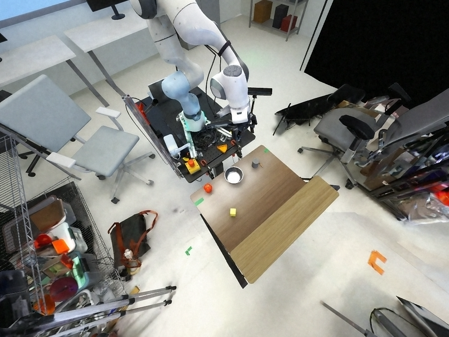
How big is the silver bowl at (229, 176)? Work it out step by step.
Physical size ≈ 11.7 cm
Opposite edges: (227, 181), (240, 168)
Size in the image = sqrt((240 - 227)^2 + (181 - 168)^2) = 18 px
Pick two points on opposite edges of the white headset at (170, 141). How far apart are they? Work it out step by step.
Physical size ≈ 15.7 cm
Opposite edges: (164, 136), (181, 150)
Size in the image = sqrt((181 - 164)^2 + (150 - 136)^2) = 22 px
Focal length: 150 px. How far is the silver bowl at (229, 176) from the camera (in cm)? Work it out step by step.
Distance from the camera = focal length * physical size / size in the image = 150 * 11.7 / 18 = 97.5 cm
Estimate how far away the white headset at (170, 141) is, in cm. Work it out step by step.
Distance from the camera = focal length * physical size / size in the image = 150 * 15.7 / 22 = 107.0 cm
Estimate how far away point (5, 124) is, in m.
1.038
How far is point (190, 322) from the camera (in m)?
1.209
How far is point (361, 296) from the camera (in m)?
1.242
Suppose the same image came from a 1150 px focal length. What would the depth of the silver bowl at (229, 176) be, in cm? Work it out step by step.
Distance from the camera = focal length * physical size / size in the image = 1150 * 11.7 / 18 = 747.5 cm
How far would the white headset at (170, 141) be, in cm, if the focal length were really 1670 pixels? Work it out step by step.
Distance from the camera = focal length * physical size / size in the image = 1670 * 15.7 / 22 = 1191.8 cm
